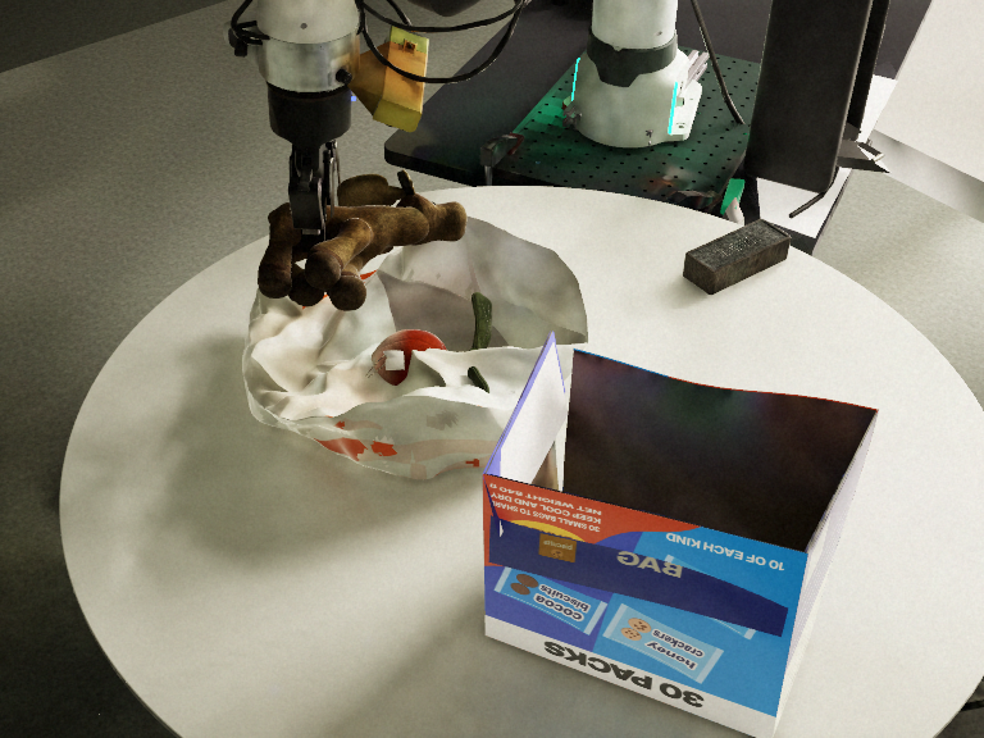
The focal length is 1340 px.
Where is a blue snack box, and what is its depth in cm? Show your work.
Location: (705, 537)
Opposite edges: (484, 469), (827, 576)
Apparent size = √((827 − 484)² + (576 − 469)²) = 359 px
Actual size ≈ 26.4 cm
Depth = focal length × actual size / apparent size = 1340 × 26.4 / 359 = 98.5 cm
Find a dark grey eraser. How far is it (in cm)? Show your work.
Location: (725, 251)
Opposite edges: (726, 234), (746, 278)
Apparent size = √((746 − 726)² + (278 − 234)²) = 48 px
Actual size ≈ 5.7 cm
Depth = focal length × actual size / apparent size = 1340 × 5.7 / 48 = 159.1 cm
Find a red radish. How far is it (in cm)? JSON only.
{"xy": [392, 349], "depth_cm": 128.7}
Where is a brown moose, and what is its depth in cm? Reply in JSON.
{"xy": [367, 231], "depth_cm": 126.4}
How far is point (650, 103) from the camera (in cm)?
180.7
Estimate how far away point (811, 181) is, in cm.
176.8
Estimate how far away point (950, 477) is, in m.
1.286
